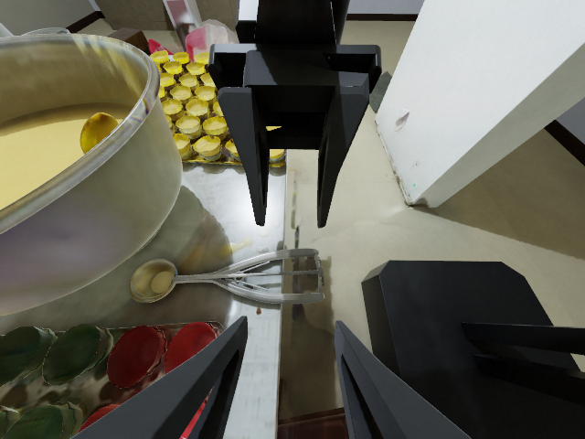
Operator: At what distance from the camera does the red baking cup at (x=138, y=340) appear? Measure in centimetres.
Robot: 16.6 cm.
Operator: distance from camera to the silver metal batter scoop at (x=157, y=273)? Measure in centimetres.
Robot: 20.4 cm.
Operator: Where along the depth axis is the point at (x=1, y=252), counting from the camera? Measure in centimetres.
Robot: 8.6 cm.
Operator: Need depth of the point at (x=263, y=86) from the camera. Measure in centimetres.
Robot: 9.6 cm.
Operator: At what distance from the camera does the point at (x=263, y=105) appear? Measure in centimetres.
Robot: 11.0 cm.
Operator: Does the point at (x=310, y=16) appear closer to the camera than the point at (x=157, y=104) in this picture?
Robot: Yes.
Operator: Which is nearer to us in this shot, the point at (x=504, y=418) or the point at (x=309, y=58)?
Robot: The point at (x=309, y=58).
